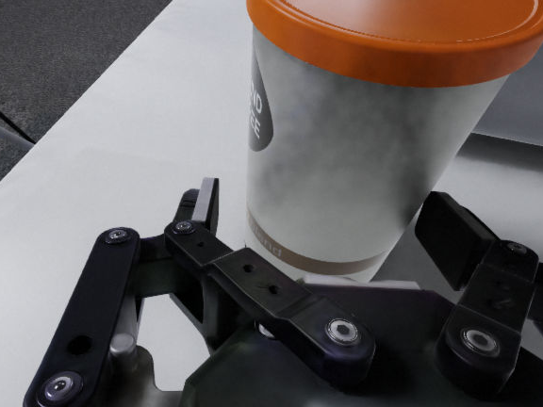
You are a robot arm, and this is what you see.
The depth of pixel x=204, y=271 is 9.2 cm.
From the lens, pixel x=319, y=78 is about 8.7 cm away.
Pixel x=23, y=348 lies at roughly 15.3 cm from the camera.
